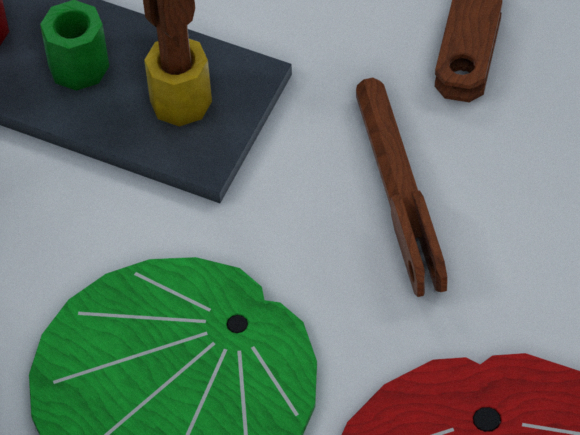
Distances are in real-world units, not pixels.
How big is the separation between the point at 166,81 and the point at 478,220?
0.18 m

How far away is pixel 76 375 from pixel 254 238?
4.95 inches

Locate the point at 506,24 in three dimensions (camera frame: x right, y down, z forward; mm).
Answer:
(124, -111, 1316)

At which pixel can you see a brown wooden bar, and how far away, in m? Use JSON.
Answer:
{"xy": [387, 149], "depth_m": 1.247}

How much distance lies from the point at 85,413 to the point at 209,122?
189 mm

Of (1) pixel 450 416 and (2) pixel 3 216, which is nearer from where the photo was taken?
(1) pixel 450 416

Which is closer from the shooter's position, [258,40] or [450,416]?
[450,416]

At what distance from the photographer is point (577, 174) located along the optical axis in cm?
125.7

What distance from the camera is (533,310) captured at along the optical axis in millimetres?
1210

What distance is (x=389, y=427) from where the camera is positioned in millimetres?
1167

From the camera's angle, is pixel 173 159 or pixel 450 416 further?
pixel 173 159

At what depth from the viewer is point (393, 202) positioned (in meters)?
1.22

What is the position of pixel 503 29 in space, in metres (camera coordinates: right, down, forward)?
(0.122, -0.107, 1.314)

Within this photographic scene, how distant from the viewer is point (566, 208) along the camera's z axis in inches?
49.00

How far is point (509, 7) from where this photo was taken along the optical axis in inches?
52.09

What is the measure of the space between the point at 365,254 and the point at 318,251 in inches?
0.98

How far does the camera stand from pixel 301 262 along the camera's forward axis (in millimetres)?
1231

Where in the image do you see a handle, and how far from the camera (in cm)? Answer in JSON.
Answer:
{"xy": [472, 16], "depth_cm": 129.9}

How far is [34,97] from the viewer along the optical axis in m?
1.28
